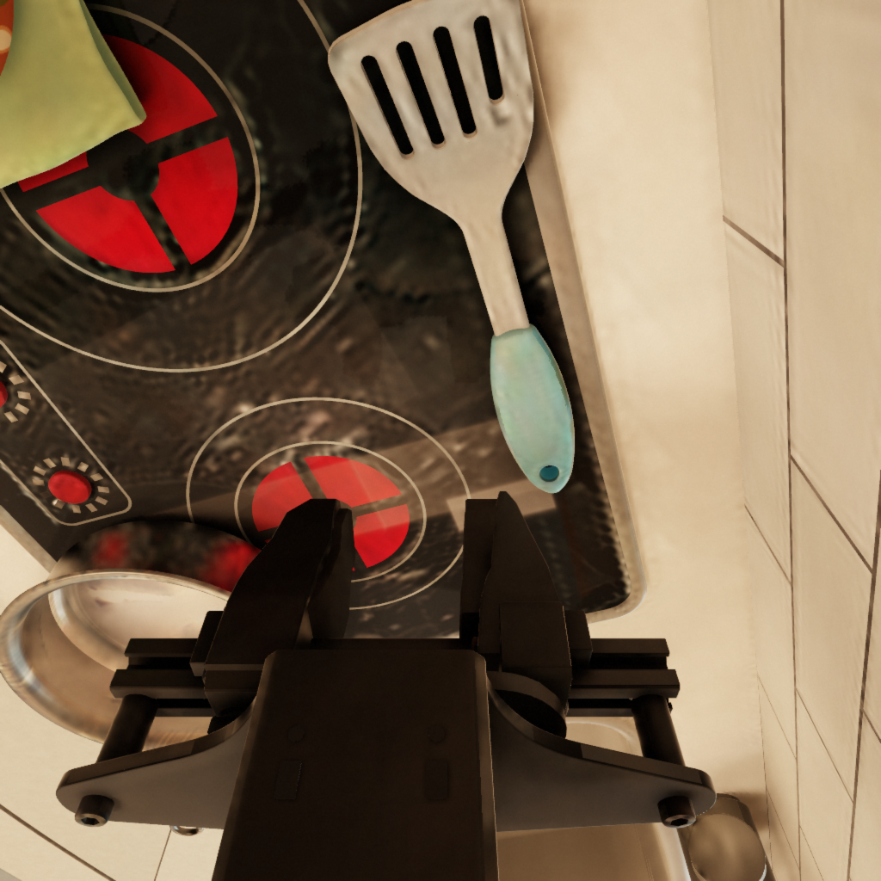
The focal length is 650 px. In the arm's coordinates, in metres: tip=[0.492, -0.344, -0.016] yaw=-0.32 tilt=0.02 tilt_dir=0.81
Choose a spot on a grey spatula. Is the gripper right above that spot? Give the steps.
Grey spatula: pixel (483, 165)
Spot straight below the gripper: (411, 418)
Offset right in the image ≈ 0.018 m
Offset up in the image ≈ 0.070 m
Image right, in the arm's axes = (cos(yaw), sin(yaw)) = (cos(-0.32), sin(-0.32)) = (0.949, -0.315)
Image up, in the arm's axes = (-sin(yaw), cos(yaw)) = (0.315, 0.949)
Move = offset right × image right + offset up × image up = 0.018 × (0.949, -0.315) + 0.070 × (0.315, 0.949) = (0.039, 0.061) m
Target = tip + move = (0.492, -0.344) + (0.039, 0.061) = (0.531, -0.283) m
Distance to move = √(0.039² + 0.061²) = 0.072 m
Lined up (within 0.02 m)? 0.072 ≥ 0.02, so no
